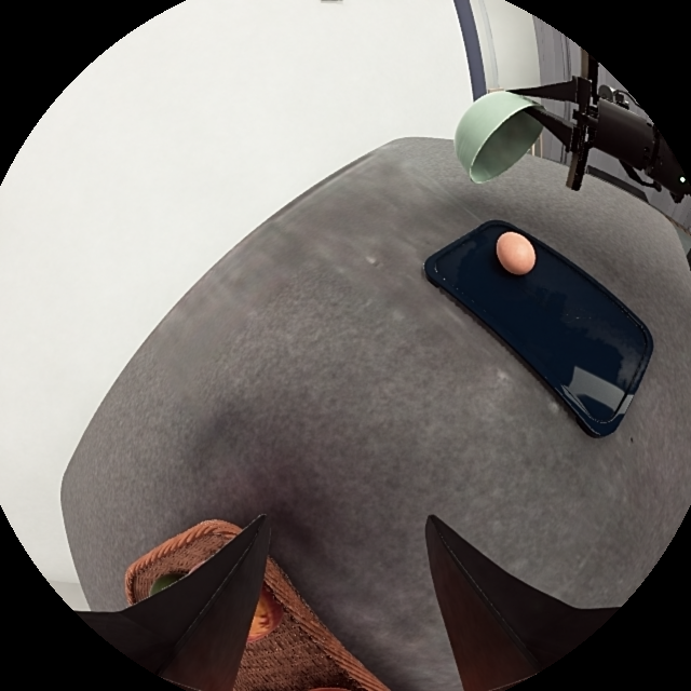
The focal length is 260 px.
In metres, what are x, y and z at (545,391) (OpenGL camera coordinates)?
(0.174, -0.040, -0.179)

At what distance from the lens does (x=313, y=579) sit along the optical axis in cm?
15.3

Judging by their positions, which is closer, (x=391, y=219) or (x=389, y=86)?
(x=391, y=219)

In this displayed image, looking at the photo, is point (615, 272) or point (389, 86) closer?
point (615, 272)

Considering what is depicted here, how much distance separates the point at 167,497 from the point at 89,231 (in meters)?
0.413

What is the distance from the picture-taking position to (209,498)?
21.3 centimetres

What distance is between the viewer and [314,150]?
476 millimetres

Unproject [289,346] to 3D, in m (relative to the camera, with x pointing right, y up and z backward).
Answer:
(-0.061, -0.001, -0.285)

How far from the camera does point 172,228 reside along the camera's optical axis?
0.361 m

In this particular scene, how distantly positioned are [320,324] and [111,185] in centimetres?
41.4

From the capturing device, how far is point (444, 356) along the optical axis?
0.745ft

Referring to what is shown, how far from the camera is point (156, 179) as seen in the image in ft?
0.958

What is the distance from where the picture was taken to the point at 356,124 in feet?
1.645

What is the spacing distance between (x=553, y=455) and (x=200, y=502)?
335 millimetres

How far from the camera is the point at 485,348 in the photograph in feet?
0.717

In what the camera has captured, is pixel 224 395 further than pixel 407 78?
No

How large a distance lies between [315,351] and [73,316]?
0.444 metres
